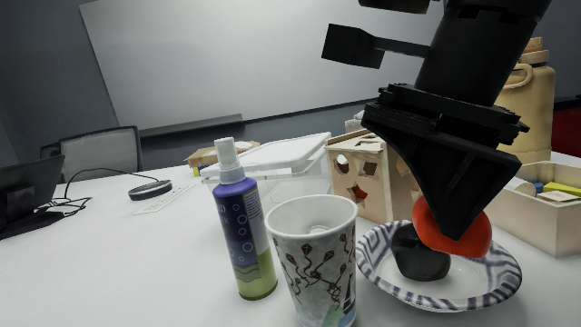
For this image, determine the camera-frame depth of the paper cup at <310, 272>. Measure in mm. 205 mm
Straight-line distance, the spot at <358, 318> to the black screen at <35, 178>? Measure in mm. 994 mm
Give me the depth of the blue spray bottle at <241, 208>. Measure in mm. 263 mm
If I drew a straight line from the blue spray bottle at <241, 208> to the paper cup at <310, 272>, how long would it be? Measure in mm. 100 mm
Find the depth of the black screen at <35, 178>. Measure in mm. 747 mm
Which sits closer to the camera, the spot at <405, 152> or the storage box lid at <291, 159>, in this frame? the spot at <405, 152>
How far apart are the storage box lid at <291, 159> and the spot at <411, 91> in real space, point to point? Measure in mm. 231 mm
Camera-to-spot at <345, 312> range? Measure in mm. 225 mm
